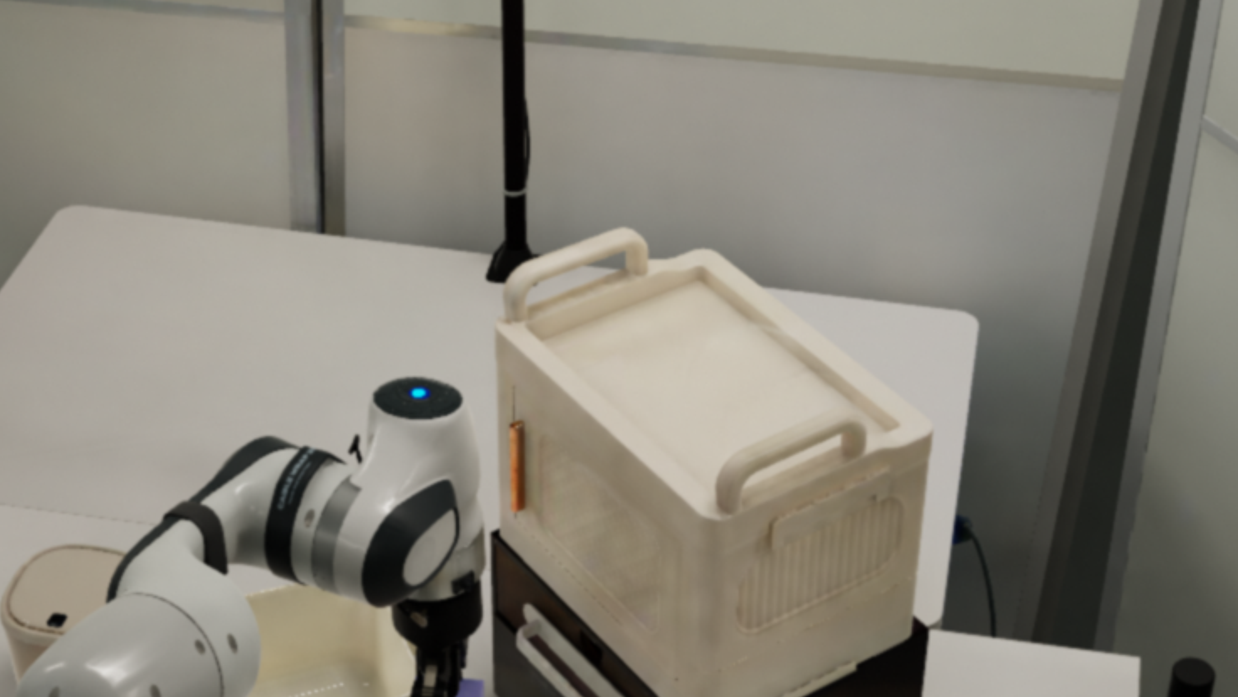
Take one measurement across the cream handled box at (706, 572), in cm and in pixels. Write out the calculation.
Real size ≈ 40.1 cm
Edges: (499, 527), (913, 617)
Size in the image = √((913 - 499)² + (617 - 527)²) = 424 px
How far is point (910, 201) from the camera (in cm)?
306.6
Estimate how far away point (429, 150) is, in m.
3.10
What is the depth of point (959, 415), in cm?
288.7
